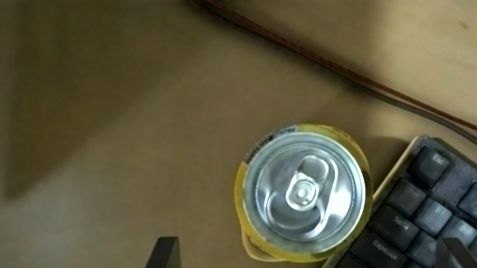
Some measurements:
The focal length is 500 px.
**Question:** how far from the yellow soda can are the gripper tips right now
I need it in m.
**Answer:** 0.050 m

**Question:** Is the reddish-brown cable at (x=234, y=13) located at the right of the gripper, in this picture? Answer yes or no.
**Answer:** no

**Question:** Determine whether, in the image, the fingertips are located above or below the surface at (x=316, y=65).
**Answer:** below

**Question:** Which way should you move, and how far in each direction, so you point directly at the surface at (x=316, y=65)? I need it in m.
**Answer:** right by 0.017 m; up by 0.041 m

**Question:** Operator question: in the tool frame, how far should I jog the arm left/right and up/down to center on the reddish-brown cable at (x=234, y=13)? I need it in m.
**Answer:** left by 0.038 m; up by 0.073 m

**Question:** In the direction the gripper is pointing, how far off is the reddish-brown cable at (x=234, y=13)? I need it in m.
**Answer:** 0.189 m

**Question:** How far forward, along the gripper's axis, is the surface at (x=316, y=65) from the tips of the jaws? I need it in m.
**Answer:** 0.178 m

